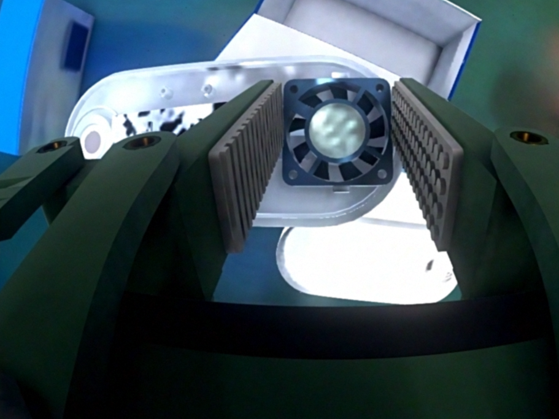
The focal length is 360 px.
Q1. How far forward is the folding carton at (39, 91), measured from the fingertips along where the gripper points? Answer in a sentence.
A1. The approach depth from the fingertips to the folding carton at (39, 91) is about 172 millimetres.

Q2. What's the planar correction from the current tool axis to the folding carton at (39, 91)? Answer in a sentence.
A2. The alignment correction needed for the folding carton at (39, 91) in the gripper's frame is 320 millimetres to the left and 11 millimetres down.

